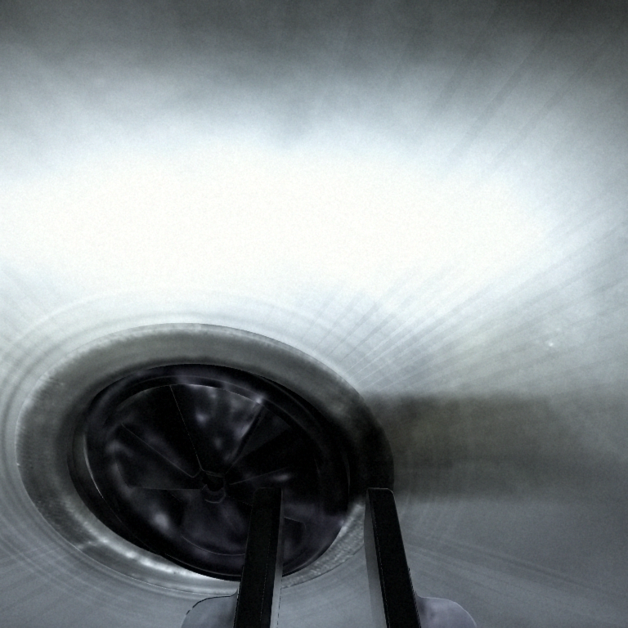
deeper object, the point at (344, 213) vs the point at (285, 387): point at (285, 387)
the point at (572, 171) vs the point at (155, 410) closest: point at (572, 171)
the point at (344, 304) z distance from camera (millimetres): 91
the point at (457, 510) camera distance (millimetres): 122
